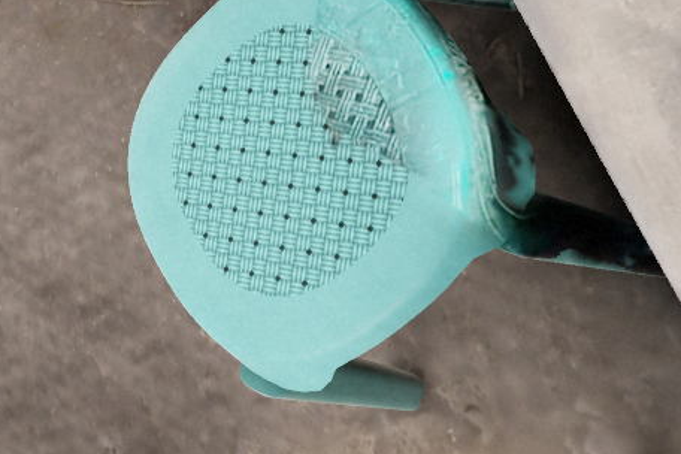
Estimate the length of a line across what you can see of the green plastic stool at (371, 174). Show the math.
Real size ≈ 30.9 cm
Edges: (170, 286), (495, 106)
Size in the image = sqrt((495 - 170)^2 + (286 - 106)^2) = 372 px
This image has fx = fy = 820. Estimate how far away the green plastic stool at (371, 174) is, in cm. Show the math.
Depth = focal length * real size / size in the image = 820 * 30.9 / 372 = 68.1 cm
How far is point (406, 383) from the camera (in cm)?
101.1
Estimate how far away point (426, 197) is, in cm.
60.0
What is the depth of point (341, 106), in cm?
64.2
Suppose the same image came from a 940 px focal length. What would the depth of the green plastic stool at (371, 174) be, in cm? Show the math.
Depth = focal length * real size / size in the image = 940 * 30.9 / 372 = 78.1 cm
